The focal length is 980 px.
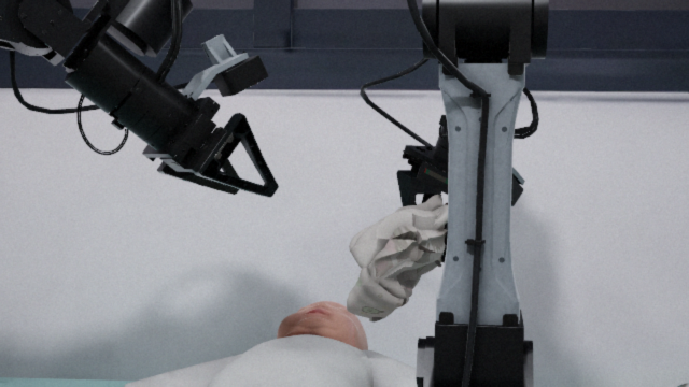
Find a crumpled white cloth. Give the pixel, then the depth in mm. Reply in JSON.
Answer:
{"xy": [415, 243], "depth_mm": 958}

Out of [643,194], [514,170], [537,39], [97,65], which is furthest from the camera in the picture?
[643,194]

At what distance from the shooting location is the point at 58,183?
4.341 feet

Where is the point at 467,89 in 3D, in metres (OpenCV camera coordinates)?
(0.090, -0.076, 0.719)

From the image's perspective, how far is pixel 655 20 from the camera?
129.4cm

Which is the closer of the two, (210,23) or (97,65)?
(97,65)

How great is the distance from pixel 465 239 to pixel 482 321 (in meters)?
0.064

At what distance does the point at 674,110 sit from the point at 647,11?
13.5 centimetres

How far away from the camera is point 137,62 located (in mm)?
890

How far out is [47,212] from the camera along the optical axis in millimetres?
1325

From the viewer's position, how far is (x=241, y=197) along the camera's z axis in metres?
1.313

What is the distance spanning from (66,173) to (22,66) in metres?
0.155

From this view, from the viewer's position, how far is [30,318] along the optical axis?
1331 mm

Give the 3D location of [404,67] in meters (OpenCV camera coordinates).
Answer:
(0.079, -0.167, 1.294)

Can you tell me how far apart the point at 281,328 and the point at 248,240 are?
223 millimetres

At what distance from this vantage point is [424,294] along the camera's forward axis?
1.306m

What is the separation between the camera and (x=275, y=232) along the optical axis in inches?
51.67

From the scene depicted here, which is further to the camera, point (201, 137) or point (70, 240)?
point (70, 240)
